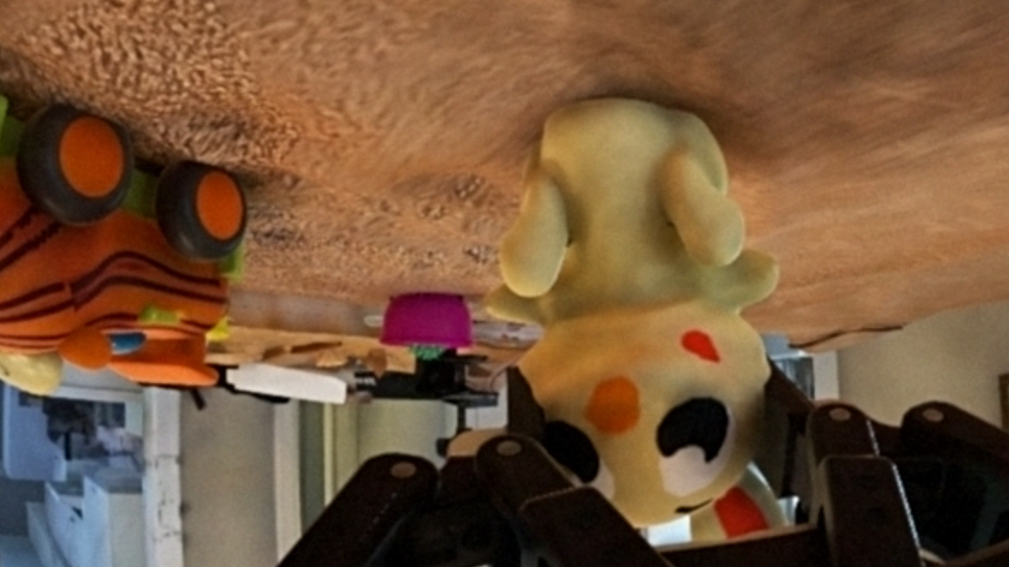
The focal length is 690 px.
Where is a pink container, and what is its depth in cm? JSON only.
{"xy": [427, 325], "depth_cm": 38.8}
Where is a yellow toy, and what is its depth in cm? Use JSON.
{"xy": [635, 217], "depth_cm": 14.7}
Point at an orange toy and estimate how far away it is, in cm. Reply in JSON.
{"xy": [36, 258], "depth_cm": 12.3}
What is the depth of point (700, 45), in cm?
12.4
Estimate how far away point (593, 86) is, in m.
0.153
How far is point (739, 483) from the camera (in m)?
0.147
